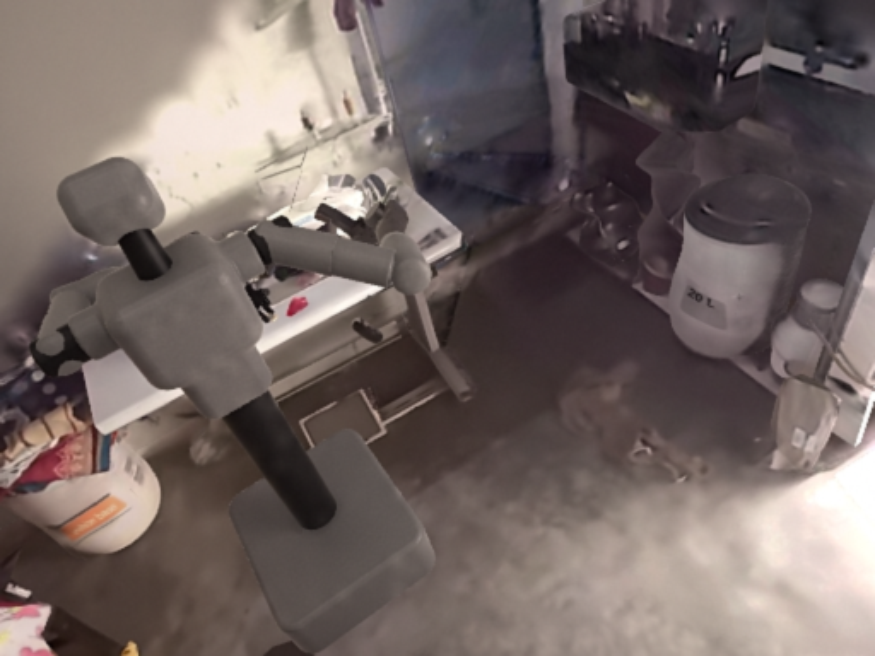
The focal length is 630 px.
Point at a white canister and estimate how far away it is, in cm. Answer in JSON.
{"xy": [730, 279], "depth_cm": 200.5}
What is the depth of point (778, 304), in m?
2.11
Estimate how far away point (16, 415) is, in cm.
189.5
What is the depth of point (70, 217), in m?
1.09
